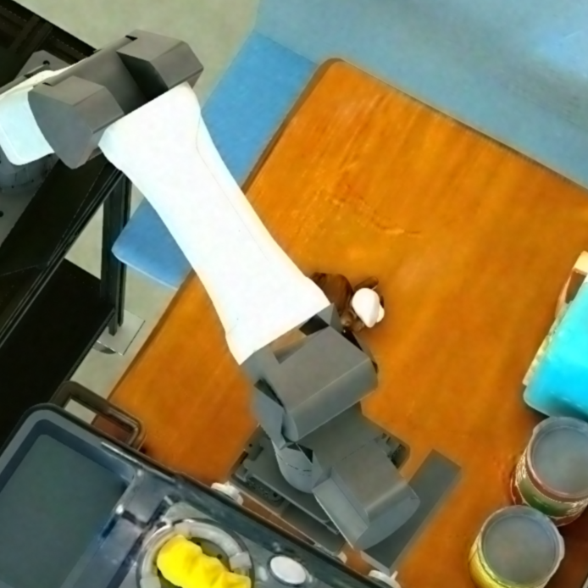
Operator: From the spot at pixel (136,371), how far is the yellow lumpy cylinder seen at (204,579) (m)? Reply in plain English.
Robot: Just about 0.2 m.
Operator: If you measured straight from the spot at pixel (274,264) to the spot at pixel (332,230) with a ruler, what would you get (m)? Reply in plain English.
Robot: Straight line: 0.5 m.
Operator: Of the two, the spot at pixel (314,491) and the spot at pixel (332,230), which is closest to the camera? Reply in plain English.
Robot: It's the spot at pixel (314,491).
Operator: Estimate the distance from the camera to the yellow lumpy cylinder seen at (204,579). Report lengths in m. Reply in plain English.
Robot: About 1.9 m.
